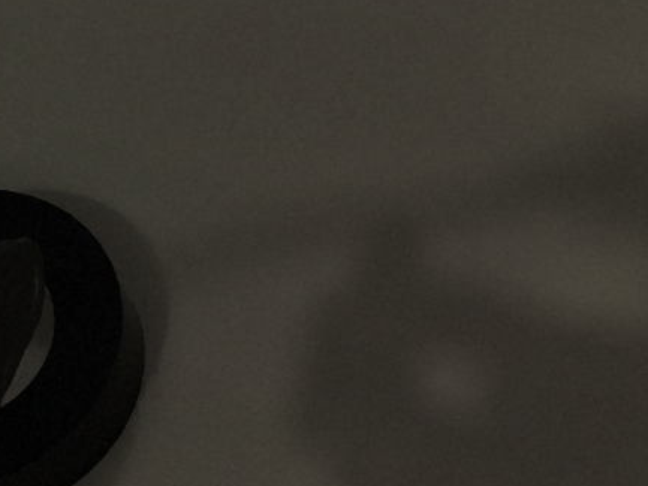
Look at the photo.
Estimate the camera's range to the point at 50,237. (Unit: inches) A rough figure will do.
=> about 10 in
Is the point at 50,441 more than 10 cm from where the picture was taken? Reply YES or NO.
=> YES
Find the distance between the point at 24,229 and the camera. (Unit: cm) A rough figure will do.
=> about 25 cm
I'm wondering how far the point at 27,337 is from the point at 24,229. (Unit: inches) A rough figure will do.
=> about 5 in
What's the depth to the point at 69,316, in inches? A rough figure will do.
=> about 10 in
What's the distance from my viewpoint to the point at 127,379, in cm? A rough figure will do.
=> about 25 cm
